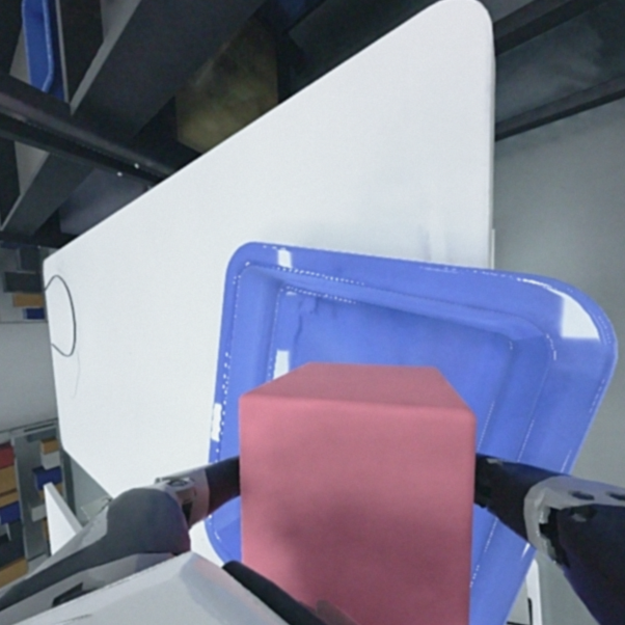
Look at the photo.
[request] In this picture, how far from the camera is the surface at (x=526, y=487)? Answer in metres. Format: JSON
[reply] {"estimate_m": 0.054}
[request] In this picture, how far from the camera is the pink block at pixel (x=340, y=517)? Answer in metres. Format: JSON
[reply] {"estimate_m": 0.060}
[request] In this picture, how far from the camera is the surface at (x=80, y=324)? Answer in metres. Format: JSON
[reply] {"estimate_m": 0.703}
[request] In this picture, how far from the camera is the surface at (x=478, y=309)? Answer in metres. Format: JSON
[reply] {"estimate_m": 0.124}
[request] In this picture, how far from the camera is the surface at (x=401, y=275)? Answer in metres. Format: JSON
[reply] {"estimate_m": 0.147}
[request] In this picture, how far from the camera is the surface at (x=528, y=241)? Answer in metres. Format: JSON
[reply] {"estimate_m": 0.717}
